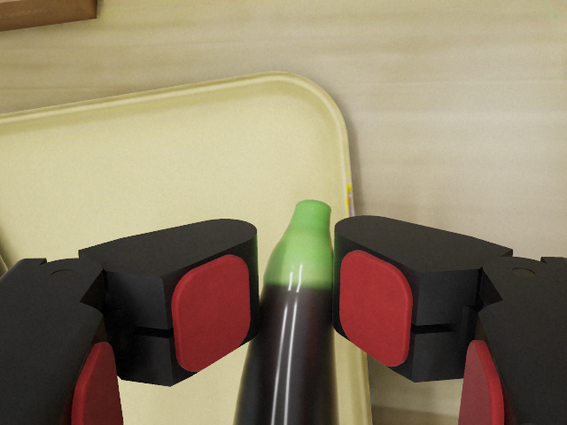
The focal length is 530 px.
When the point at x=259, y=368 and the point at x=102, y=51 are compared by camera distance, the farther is the point at x=102, y=51.
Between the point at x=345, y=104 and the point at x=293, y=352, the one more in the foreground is the point at x=293, y=352.
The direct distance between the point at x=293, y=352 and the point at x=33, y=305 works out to 87 mm.
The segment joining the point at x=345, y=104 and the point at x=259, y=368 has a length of 193 mm.
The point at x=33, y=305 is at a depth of 132 mm.
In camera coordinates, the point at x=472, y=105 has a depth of 309 mm.
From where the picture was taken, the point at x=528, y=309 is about 128 mm away.
